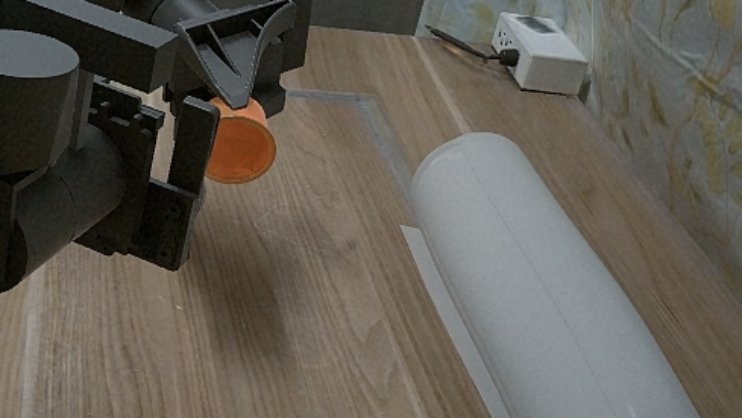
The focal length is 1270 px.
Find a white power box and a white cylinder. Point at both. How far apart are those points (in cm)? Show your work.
White power box: pixel (556, 72), depth ≈ 147.4 cm
White cylinder: pixel (471, 198), depth ≈ 102.4 cm
Gap in the image plane ≈ 25.1 cm
Depth gap = 147.4 − 102.4 = 45.0 cm
Total distance = √(gap in the image plane² + depth gap²) = √(25.1² + 45.0²) = 51.5 cm
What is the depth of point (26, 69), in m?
0.58
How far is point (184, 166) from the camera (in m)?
0.70
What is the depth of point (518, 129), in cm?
138.6
